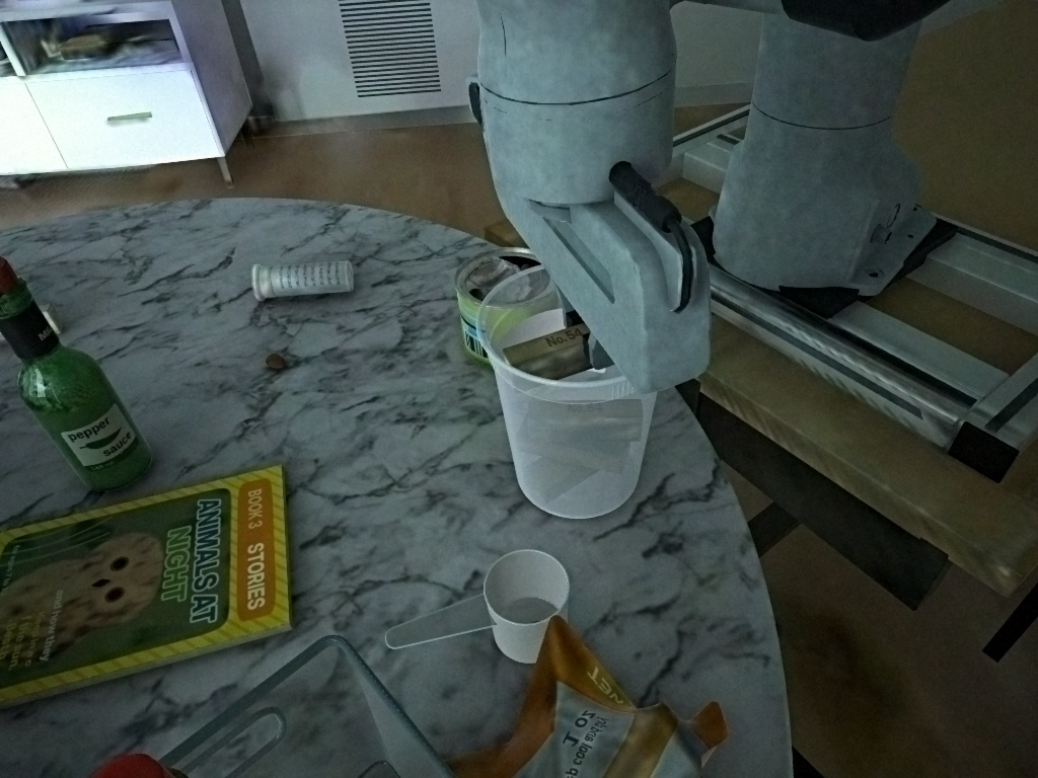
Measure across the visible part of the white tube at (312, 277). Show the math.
Actual size ~ 7.4 cm
Opposite edges: (271, 281), (353, 275)
Size in pixels = sqrt((353 - 271)**2 + (281 - 275)**2) = 82 px
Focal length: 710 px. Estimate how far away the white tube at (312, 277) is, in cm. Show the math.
Depth = focal length * actual size / size in pixels = 710 * 7.4 / 82 = 64.1 cm
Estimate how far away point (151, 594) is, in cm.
43.6
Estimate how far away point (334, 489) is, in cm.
50.1
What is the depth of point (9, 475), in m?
0.53
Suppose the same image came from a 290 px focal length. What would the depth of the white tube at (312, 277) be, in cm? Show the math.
Depth = focal length * actual size / size in pixels = 290 * 7.4 / 82 = 26.2 cm
